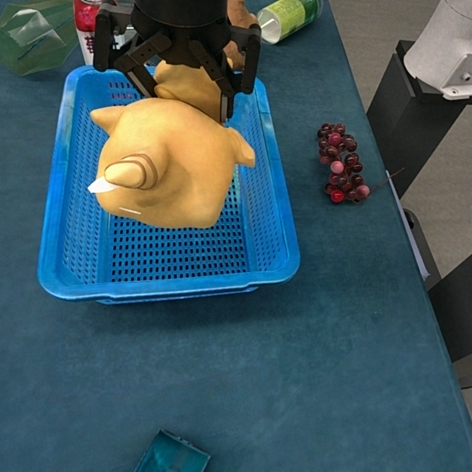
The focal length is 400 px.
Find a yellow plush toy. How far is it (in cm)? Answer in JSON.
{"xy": [158, 185], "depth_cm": 35.4}
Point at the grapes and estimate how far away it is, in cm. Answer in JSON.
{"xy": [328, 150], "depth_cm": 61.3}
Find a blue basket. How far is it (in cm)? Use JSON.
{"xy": [64, 284], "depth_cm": 38.8}
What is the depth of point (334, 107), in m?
0.763
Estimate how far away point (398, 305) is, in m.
0.572
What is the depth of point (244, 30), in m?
0.357
